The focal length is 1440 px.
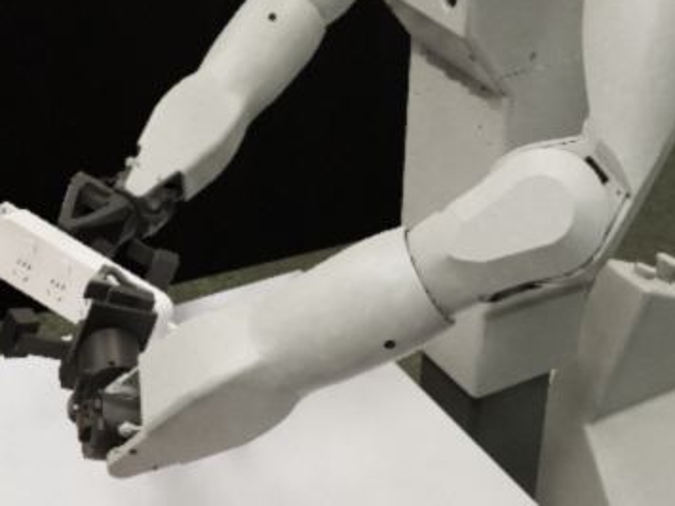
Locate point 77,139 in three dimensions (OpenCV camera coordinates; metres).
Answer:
(-0.496, -0.216, 2.773)

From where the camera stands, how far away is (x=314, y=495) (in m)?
1.489

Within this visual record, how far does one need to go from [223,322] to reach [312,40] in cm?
60.6

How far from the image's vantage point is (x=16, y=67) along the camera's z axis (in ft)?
8.730

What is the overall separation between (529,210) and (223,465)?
1.745 feet

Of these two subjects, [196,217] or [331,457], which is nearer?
[331,457]

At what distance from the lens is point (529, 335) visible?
164.8 cm

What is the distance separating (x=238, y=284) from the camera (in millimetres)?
2998

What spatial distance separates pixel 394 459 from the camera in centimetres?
154.0

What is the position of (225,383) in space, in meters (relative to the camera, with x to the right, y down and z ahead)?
(-0.095, 0.110, 1.225)

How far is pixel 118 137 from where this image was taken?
2.789 meters

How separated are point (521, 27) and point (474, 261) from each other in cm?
33.9

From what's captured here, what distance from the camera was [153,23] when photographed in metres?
2.721

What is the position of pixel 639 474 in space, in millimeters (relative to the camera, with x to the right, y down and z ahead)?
(390, 286, 1844)

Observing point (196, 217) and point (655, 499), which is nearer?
point (655, 499)

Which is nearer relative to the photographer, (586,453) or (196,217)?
(586,453)

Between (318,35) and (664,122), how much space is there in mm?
710

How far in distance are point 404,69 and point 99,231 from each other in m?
1.534

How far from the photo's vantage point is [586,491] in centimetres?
184.5

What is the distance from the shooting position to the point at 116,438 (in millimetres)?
1282

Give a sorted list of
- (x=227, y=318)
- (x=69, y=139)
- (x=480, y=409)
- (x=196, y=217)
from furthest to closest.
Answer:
(x=196, y=217), (x=69, y=139), (x=480, y=409), (x=227, y=318)

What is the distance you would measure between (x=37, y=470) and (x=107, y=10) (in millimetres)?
1329

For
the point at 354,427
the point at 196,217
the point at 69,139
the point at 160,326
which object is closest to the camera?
the point at 160,326
